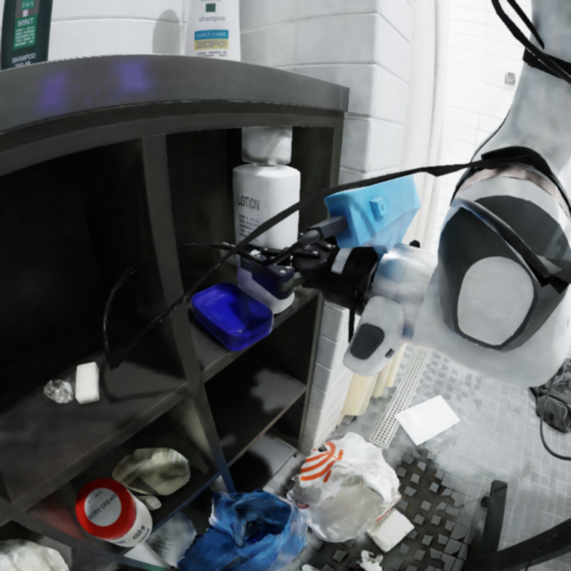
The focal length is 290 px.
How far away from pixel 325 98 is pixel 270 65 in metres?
0.16

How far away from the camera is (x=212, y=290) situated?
1.238 ft

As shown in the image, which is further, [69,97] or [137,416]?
[137,416]

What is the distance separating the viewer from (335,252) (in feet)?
0.91

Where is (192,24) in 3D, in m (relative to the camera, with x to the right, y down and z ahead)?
(-0.111, -0.314, 0.243)

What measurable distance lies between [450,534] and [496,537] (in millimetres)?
142

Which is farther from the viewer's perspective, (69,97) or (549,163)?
(549,163)

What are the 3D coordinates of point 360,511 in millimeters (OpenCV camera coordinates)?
(151, 456, 459)

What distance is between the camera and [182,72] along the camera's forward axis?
0.15 m

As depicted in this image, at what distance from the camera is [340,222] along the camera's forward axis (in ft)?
0.61

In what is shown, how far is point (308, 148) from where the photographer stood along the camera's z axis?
0.37 meters

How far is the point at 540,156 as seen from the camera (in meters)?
0.12

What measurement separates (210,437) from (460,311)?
0.35 metres

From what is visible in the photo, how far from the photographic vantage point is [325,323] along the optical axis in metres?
0.52

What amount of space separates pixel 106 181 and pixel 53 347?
242 millimetres

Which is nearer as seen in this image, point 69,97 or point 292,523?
point 69,97

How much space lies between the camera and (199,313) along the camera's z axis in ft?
1.13
